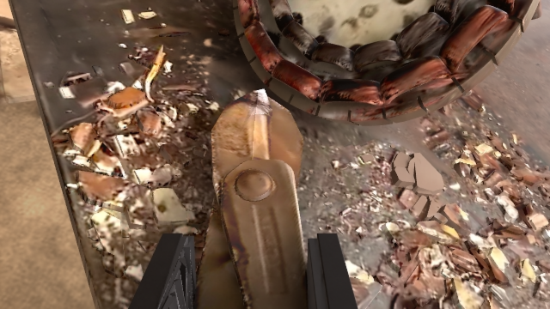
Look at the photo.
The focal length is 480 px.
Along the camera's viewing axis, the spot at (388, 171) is 26.0 centimetres out.
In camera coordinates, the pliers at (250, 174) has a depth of 17.9 centimetres.
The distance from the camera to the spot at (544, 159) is 31.4 centimetres.
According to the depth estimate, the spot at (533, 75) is 38.3 centimetres from the camera.
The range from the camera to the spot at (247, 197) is 17.4 centimetres.
